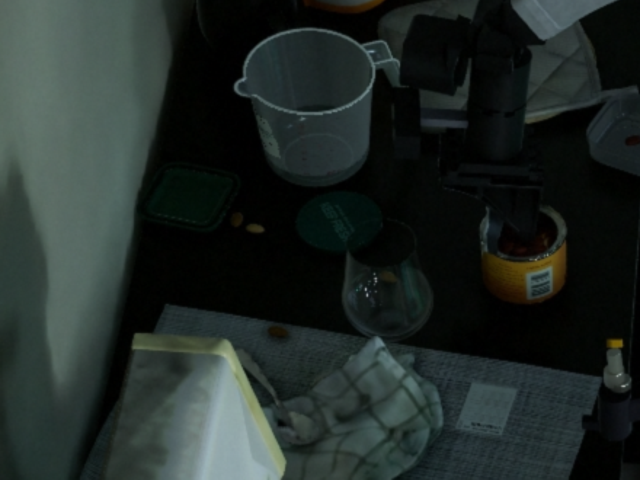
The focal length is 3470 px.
The real-world width of the green square lid is close to nine centimetres.
From the image, the width of the clear round glass is estimated at eight centimetres.
distance from the clear round glass located at x=371, y=300 to the green square lid located at x=184, y=202 is roughly thirty centimetres
The real-world length of the clear round glass comes to approximately twelve centimetres.
The range from the camera to the clear round glass is three hundred thirty-two centimetres.
From the translucent jug located at x=291, y=80 to the yellow tin located at x=496, y=275 it is thirty-four centimetres.
From the lens, the green square lid is about three hundred fifty-three centimetres away.
